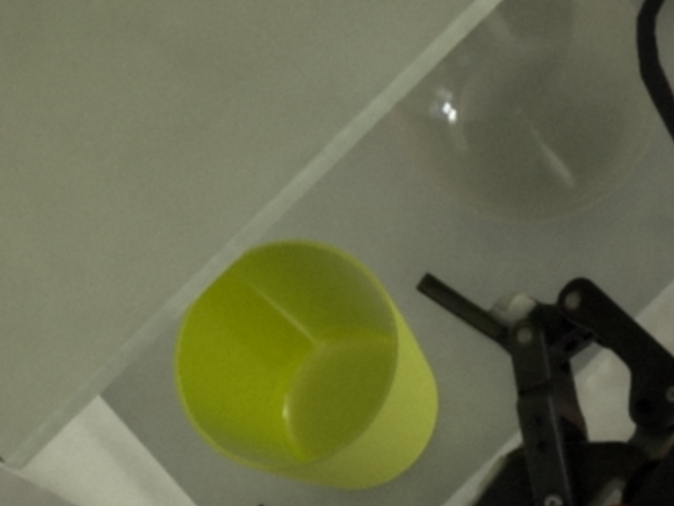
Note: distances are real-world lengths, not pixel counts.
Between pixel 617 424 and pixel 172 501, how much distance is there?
8.31 inches

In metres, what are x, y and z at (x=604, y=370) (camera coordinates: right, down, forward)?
(0.094, 0.041, 1.231)

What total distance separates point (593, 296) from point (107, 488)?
0.164 m

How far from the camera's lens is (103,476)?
1.090 m

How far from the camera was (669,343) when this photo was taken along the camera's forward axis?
1281mm

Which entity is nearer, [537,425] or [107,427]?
[537,425]

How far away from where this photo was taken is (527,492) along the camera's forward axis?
1.089 metres

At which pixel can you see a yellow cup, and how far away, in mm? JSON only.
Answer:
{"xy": [307, 397], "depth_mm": 1205}

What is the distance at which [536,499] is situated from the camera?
3.546 feet

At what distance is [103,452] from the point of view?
1.129 meters

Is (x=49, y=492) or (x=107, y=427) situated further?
(x=107, y=427)

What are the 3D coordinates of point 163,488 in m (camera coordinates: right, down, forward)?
(-0.058, 0.079, 1.175)

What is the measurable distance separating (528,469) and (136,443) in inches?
7.03

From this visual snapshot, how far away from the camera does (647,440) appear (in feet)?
3.561

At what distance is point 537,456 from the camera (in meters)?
1.084

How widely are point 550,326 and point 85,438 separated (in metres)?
0.153

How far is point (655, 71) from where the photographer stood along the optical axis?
0.921m

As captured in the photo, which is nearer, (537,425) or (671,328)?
(537,425)
